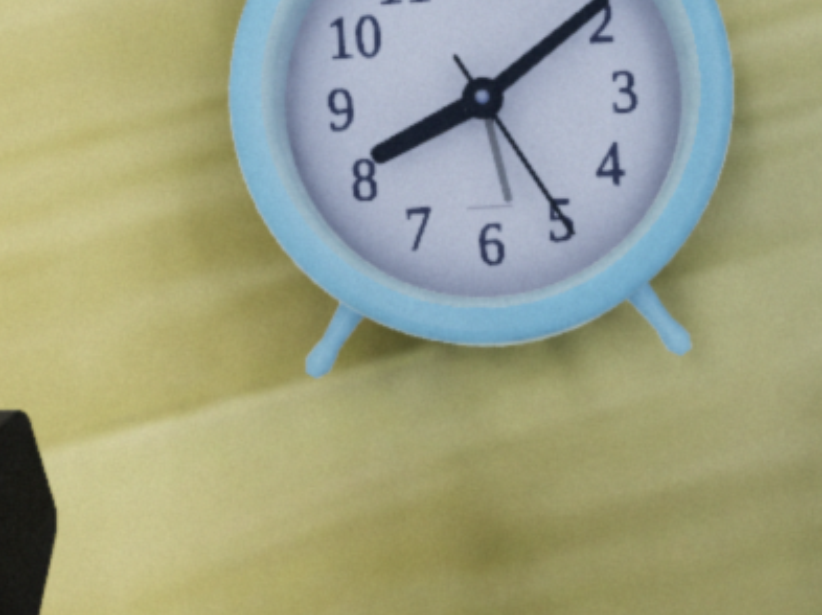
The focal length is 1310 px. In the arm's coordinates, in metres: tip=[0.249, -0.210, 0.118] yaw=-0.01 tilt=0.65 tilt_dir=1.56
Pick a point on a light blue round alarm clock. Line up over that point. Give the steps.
Light blue round alarm clock: pixel (392, 126)
Spot straight below the gripper: (531, 399)
Gap right in the picture ≈ -0.023 m
Gap up in the picture ≈ 0.047 m
Picture right, in the arm's axes = (cos(yaw), sin(yaw)) = (cos(-0.01), sin(-0.01)) = (1.000, -0.010)
Picture up, in the arm's axes = (-sin(yaw), cos(yaw)) = (0.010, 1.000)
Move = gap right * picture right + gap up * picture up = -0.023 * (1.000, -0.010) + 0.047 * (0.010, 1.000) = (-0.023, 0.047) m
Goal = tip + move = (0.249, -0.210) + (-0.023, 0.047) = (0.226, -0.163) m
Distance to move = sqrt((-0.023)^2 + 0.047^2) = 0.052 m
Lined up before moving (within 0.02 m)? 0.052 >= 0.02, so no
